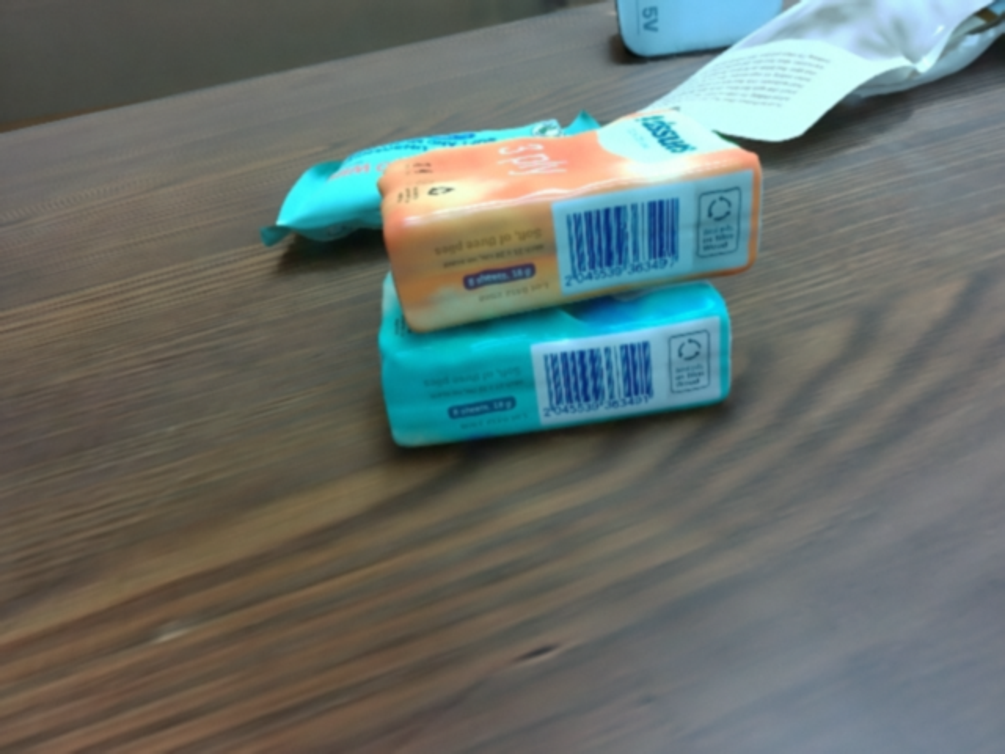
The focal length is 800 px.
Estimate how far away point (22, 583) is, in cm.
15.6
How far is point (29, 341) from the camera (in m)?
0.256
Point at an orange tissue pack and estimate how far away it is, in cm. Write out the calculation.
Location: (456, 244)
Opposite edges: (386, 248), (761, 178)
Size in the image = sqrt((761 - 386)**2 + (248 - 178)**2) = 381 px
Actual size ~ 7.1 cm
Depth = focal length * actual size / size in the image = 800 * 7.1 / 381 = 14.9 cm
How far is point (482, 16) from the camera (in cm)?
64.7
